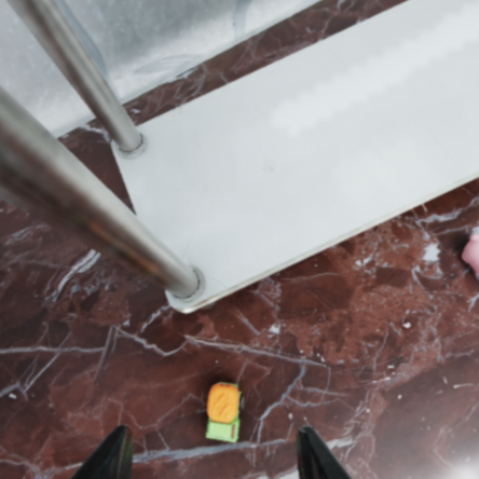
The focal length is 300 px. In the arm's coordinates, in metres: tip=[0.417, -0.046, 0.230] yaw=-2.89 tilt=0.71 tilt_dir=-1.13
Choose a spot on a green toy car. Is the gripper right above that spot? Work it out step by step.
Green toy car: at (221, 404)
Going straight down, the gripper lands at: (258, 386)
Error right in the image: about -0.028 m
Error up in the image: about -0.011 m
Image right, in the arm's axes = (cos(yaw), sin(yaw)) = (cos(-2.89), sin(-2.89)) = (-0.969, -0.249)
Image up, in the arm's axes = (-sin(yaw), cos(yaw)) = (0.249, -0.969)
Move = error right * image right + error up * image up = -0.028 * (-0.969, -0.249) + (-0.011) * (0.249, -0.969) = (0.024, 0.018) m
New position = tip + move = (0.417, -0.046) + (0.024, 0.018) = (0.441, -0.028) m
Length of the move = sqrt(0.024^2 + 0.018^2) = 0.030 m
Lined up (within 0.02 m)? 0.030 >= 0.02, so no
